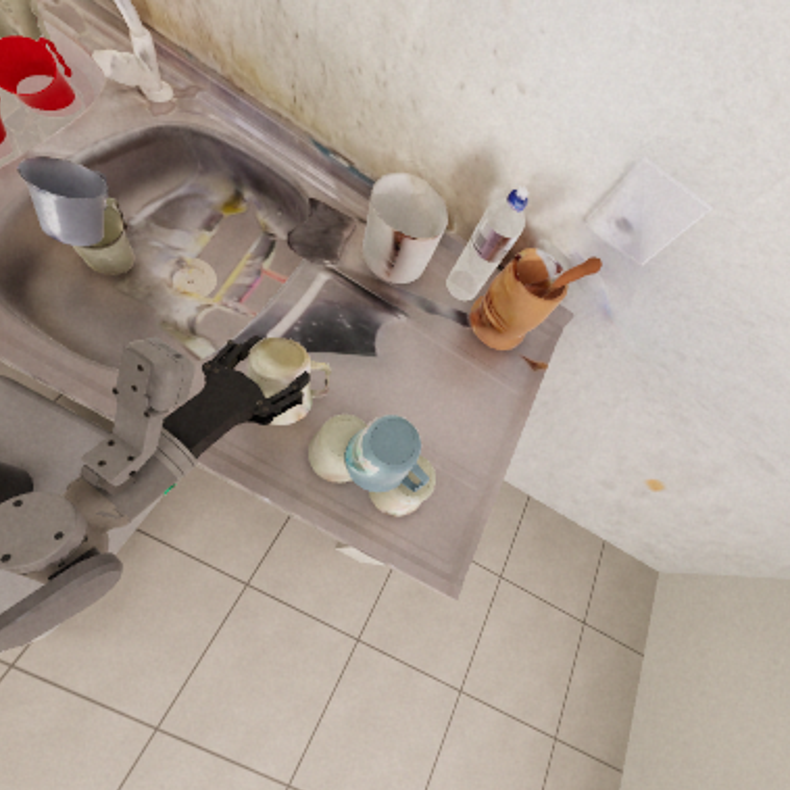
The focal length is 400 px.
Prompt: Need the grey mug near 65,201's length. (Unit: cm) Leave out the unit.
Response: 10.9

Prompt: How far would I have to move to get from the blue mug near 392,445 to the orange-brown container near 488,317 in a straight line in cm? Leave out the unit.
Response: 35.4

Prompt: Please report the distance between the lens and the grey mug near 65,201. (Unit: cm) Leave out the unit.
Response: 51.6

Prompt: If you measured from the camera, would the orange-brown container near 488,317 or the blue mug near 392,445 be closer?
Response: blue mug

